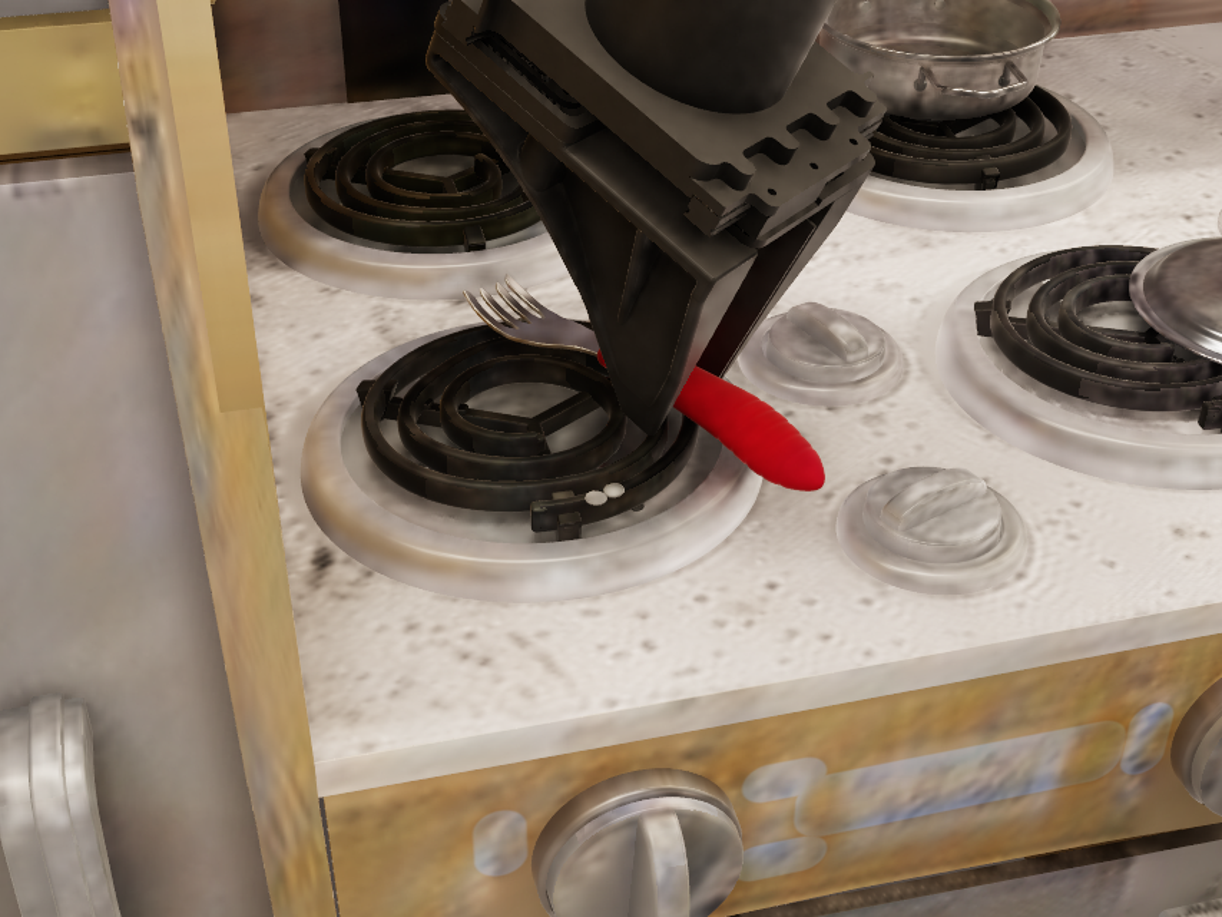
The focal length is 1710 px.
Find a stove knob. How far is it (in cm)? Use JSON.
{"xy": [850, 347], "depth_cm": 53.7}
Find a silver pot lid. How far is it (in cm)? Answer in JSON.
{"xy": [1219, 315], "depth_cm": 53.5}
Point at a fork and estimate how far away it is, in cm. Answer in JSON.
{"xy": [780, 454], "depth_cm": 47.5}
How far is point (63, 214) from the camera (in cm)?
31.8
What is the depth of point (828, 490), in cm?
50.1
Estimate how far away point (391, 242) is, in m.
0.595
